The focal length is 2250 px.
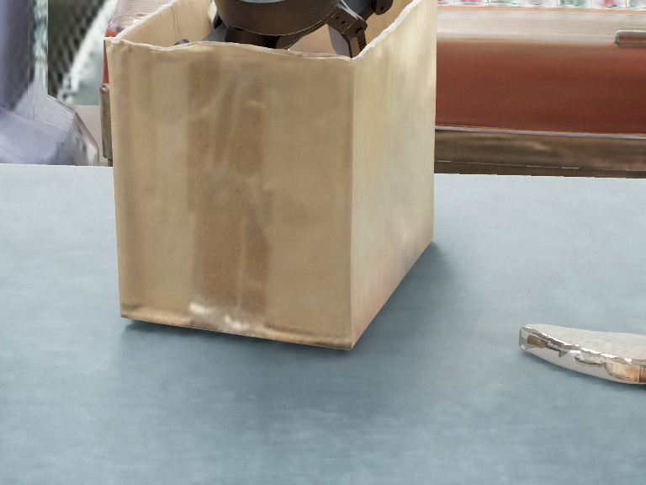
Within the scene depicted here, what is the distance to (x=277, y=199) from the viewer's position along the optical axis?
1166mm

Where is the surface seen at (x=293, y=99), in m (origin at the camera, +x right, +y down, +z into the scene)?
(-0.015, -0.073, 1.147)

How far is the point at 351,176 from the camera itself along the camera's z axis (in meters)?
1.16

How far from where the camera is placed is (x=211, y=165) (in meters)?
1.17

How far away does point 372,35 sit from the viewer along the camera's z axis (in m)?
1.36

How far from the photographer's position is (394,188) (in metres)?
1.25

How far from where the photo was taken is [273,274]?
3.863ft

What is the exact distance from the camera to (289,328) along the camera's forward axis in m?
1.18

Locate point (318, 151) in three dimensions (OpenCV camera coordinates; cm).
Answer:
(-0.2, -4.7, 115.3)

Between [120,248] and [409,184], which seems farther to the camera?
[409,184]

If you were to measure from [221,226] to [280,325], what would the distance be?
6.0 cm

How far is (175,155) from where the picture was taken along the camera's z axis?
1174 mm

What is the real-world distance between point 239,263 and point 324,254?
0.154 feet

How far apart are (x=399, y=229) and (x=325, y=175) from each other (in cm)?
13.3

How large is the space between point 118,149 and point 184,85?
53 millimetres

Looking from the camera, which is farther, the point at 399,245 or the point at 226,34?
the point at 399,245
